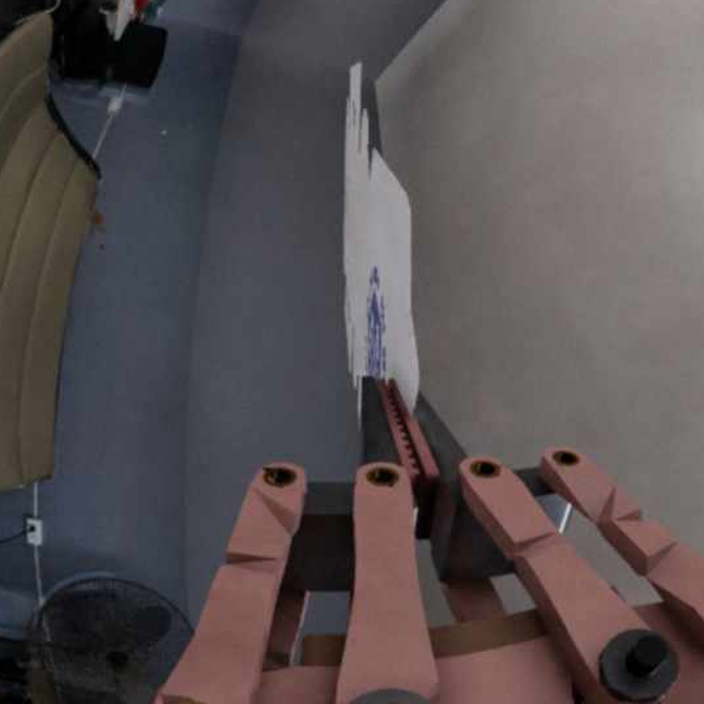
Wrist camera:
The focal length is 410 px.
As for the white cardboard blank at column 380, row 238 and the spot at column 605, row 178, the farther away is the spot at column 605, row 178.
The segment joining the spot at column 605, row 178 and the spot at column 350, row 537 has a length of 1.8 meters.
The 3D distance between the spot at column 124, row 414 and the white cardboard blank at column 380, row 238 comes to 2.0 meters.
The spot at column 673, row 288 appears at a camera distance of 1.1 meters.
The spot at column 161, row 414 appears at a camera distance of 1.9 meters.
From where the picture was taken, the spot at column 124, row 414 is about 1.8 meters away.
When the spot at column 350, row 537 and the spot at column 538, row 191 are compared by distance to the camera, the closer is the spot at column 350, row 537.
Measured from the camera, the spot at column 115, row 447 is 1.7 meters away.
